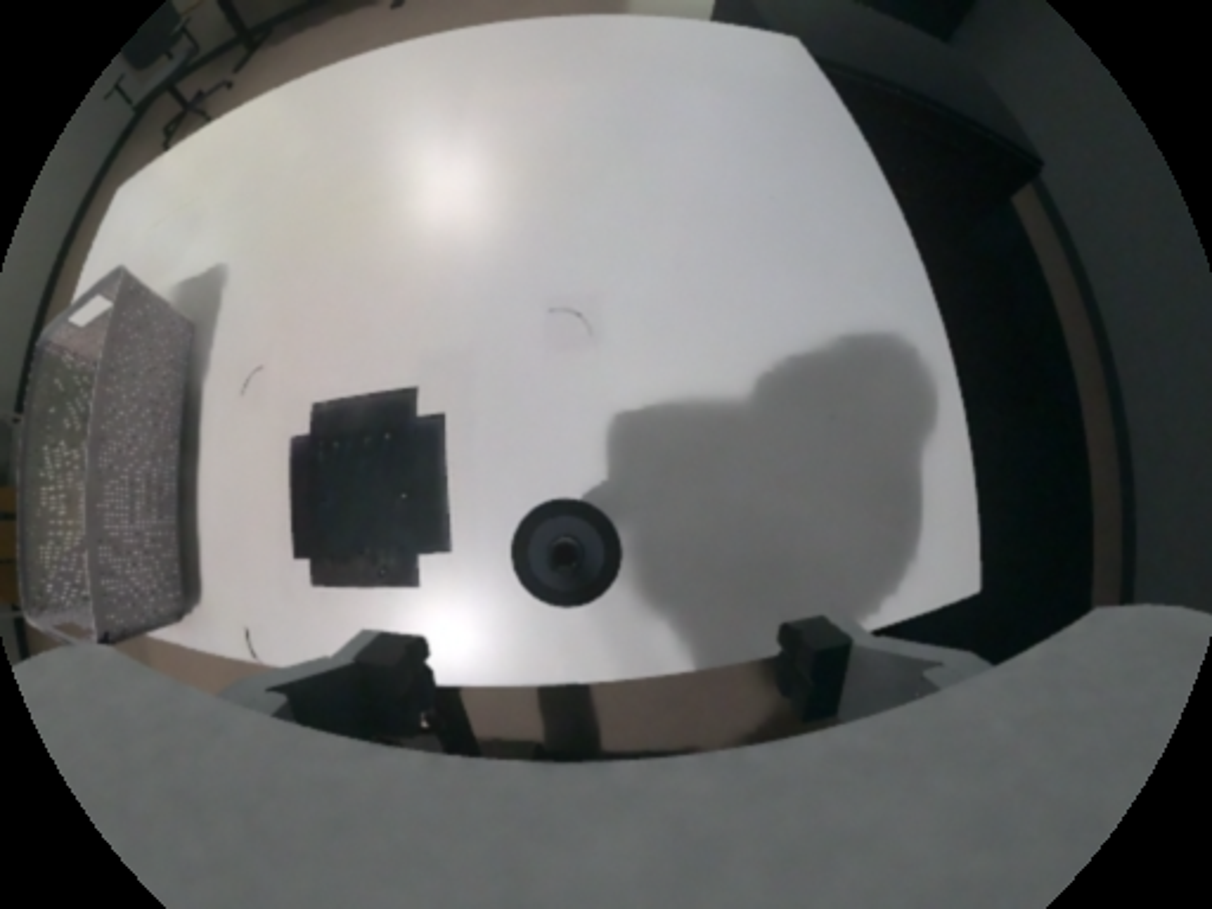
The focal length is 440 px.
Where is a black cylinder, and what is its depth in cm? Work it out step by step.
Position in the image: (566, 552)
Edges: (527, 513), (605, 591)
Size in the image = sqrt((605 - 527)^2 + (591 - 513)^2) = 110 px
Actual size: about 3.3 cm
Depth = focal length * actual size / size in the image = 440 * 3.3 / 110 = 13.2 cm
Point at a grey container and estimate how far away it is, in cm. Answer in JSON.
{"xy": [133, 351], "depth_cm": 22.2}
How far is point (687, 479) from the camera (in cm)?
30.8
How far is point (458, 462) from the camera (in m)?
0.304
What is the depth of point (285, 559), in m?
0.287
